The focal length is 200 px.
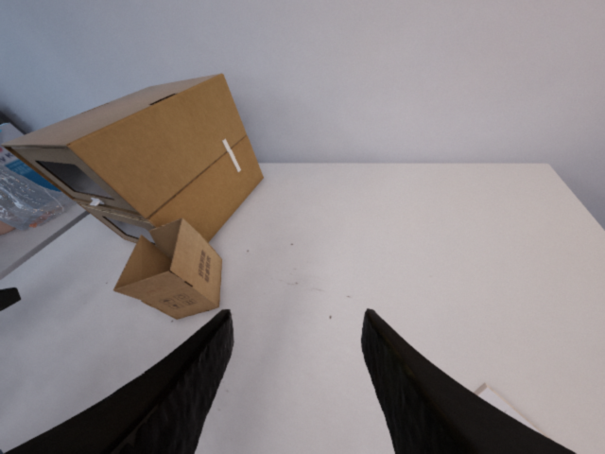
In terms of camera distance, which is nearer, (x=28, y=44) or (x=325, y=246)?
(x=325, y=246)

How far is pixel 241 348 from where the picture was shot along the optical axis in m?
0.320

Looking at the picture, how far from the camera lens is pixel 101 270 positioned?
1.659ft

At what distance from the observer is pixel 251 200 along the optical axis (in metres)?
0.586

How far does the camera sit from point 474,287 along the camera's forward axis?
316 millimetres

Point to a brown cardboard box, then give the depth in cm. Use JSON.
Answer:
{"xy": [131, 156], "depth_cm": 32.8}

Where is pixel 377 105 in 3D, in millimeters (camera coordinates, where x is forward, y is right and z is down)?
(499, 187, -303)

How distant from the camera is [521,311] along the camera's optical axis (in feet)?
0.929

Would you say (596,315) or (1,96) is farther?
(1,96)

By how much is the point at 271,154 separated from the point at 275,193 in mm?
200

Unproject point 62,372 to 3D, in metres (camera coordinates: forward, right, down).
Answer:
(0.349, -0.418, 0.253)

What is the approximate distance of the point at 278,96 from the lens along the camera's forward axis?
21.92 inches

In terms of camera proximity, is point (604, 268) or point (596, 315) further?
point (604, 268)

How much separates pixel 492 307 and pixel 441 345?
0.324 ft

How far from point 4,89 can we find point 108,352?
1432 millimetres

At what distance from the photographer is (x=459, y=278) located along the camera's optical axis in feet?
1.080

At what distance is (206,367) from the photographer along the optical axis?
0.078 meters

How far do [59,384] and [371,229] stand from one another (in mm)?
622
